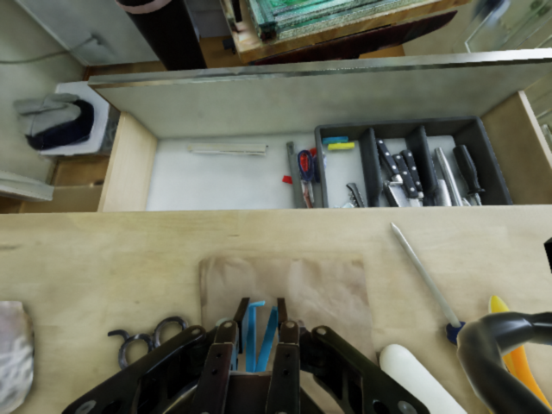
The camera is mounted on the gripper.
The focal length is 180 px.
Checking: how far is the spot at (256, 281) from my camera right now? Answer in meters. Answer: It's 0.18 meters away.
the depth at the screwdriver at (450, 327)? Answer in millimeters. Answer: 157 millimeters, roughly.
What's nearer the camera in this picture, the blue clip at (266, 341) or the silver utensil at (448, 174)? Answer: The blue clip is in front.
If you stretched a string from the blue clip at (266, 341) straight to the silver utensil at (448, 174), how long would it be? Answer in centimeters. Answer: approx 46 centimeters
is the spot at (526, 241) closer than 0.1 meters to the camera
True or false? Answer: False
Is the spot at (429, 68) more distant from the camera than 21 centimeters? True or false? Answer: True
